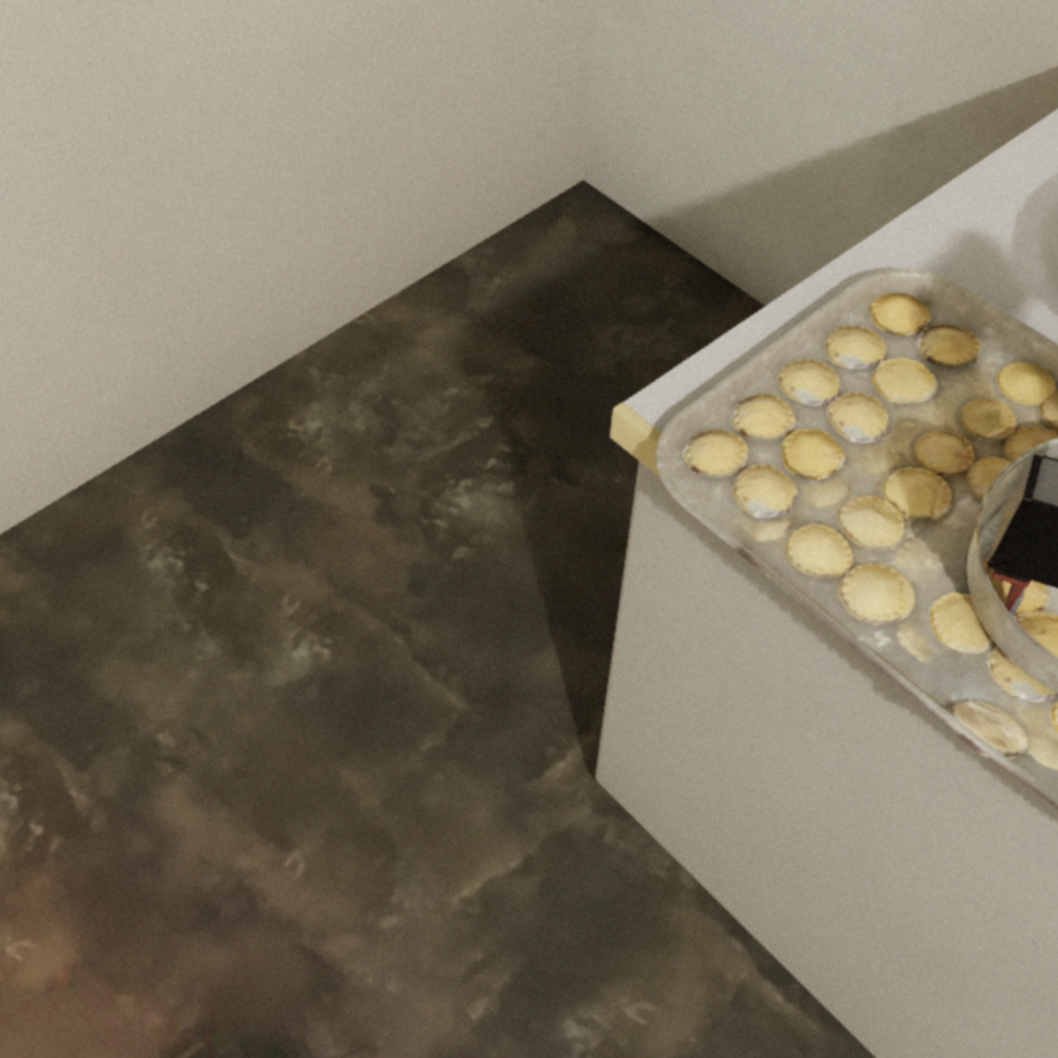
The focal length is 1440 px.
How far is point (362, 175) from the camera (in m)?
2.35
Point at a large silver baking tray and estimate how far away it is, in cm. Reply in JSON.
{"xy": [930, 556], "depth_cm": 122.4}
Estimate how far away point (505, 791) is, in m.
2.01
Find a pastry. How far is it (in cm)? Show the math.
Location: (885, 315)
Edges: (871, 315), (930, 315)
Size in pixels = 930 - 871 = 59 px
Actual size ≈ 5.5 cm
Distance = focal length · actual size / size in pixels = 1440 · 5.5 / 59 = 134.2 cm
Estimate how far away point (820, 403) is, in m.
1.33
